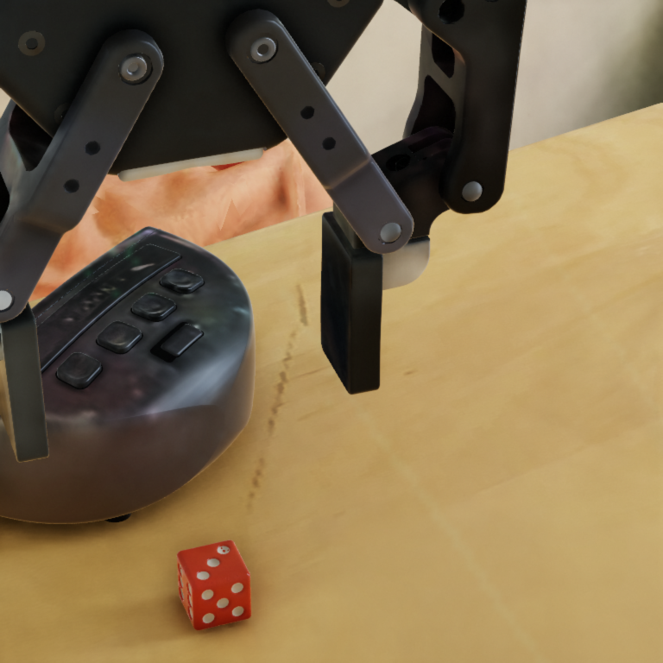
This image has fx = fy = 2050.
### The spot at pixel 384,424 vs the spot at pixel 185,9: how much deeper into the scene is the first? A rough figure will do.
16 centimetres

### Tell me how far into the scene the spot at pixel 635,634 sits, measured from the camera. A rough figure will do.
49 centimetres

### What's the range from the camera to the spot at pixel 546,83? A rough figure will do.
104 centimetres

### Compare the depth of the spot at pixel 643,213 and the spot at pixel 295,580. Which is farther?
the spot at pixel 643,213

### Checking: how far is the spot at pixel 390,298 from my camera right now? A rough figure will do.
61 centimetres

